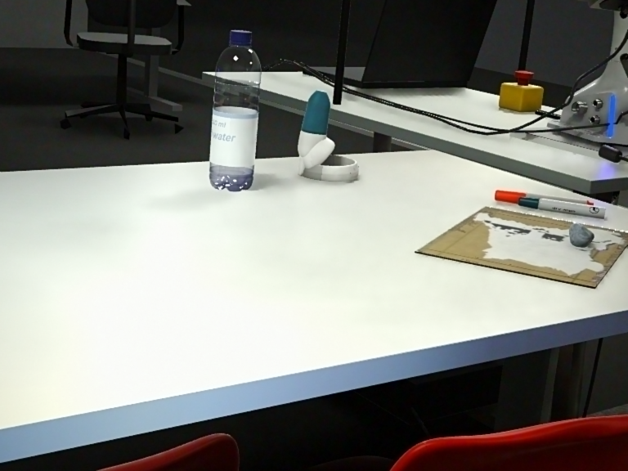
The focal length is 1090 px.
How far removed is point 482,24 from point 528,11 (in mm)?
146

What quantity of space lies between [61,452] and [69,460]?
41mm

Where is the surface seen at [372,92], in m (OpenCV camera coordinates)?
(0.133, -0.325, 2.477)

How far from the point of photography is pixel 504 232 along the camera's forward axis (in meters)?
1.40

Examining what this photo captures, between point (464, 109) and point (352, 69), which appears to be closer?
point (464, 109)

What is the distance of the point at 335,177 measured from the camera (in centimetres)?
160.4

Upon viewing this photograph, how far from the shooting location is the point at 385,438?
2464mm

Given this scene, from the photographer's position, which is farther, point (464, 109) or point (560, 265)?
point (464, 109)

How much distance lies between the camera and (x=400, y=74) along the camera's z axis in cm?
256.4

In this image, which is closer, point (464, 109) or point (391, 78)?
point (464, 109)

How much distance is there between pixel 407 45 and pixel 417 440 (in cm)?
90.9

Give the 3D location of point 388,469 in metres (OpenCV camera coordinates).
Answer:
(0.092, 0.291, 1.349)

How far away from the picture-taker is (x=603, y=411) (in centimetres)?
272.1

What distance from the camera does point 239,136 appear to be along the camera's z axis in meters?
1.46

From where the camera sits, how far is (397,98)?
2421 mm

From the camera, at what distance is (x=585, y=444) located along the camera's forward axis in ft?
2.65

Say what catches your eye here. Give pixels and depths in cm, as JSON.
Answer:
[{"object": "water bottle", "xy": [235, 81], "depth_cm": 144.2}, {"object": "marker", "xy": [577, 208], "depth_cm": 152.8}, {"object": "hand controller", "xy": [309, 141], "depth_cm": 160.1}, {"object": "stop button box", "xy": [518, 95], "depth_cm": 237.0}, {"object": "board", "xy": [488, 246], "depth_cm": 132.3}]

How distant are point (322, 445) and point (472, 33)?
1042 mm
